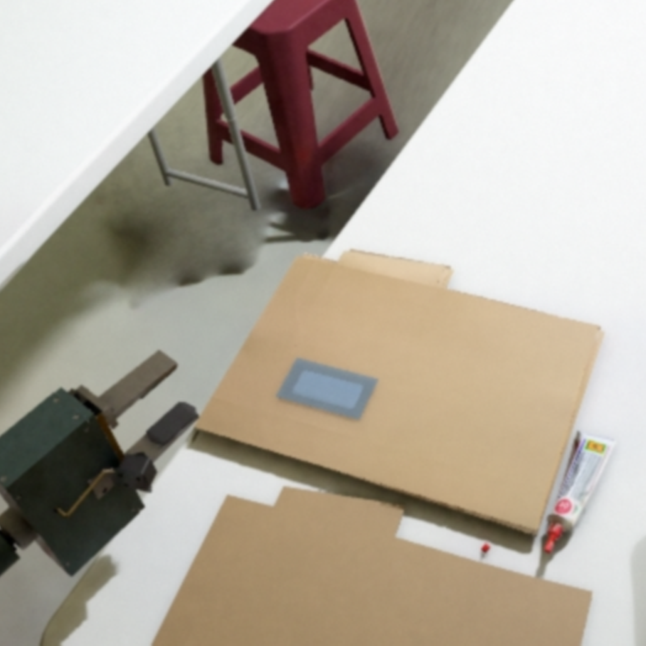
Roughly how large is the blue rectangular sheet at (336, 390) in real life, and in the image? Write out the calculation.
True size: about 9.3 cm
Edge pixels: (286, 376), (368, 399)
Size in pixels = sqrt((368 - 286)^2 + (399 - 376)^2) = 85 px
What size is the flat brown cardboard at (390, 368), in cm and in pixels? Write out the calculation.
True size: about 36.0 cm
Edge pixels: (254, 327), (570, 422)
Size in pixels = sqrt((570 - 254)^2 + (422 - 327)^2) = 330 px
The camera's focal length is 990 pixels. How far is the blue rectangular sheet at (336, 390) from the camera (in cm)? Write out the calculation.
Distance = focal length * true size / size in pixels = 990 * 9.3 / 85 = 108.3 cm
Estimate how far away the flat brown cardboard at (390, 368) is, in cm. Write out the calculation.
Distance = focal length * true size / size in pixels = 990 * 36.0 / 330 = 108.0 cm
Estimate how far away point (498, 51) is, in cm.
144.7
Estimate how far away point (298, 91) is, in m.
2.153
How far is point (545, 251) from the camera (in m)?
1.169
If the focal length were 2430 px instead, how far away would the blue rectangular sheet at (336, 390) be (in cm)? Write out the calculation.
Distance = focal length * true size / size in pixels = 2430 * 9.3 / 85 = 265.9 cm
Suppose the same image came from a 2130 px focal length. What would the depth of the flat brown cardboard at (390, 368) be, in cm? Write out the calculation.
Distance = focal length * true size / size in pixels = 2130 * 36.0 / 330 = 232.4 cm
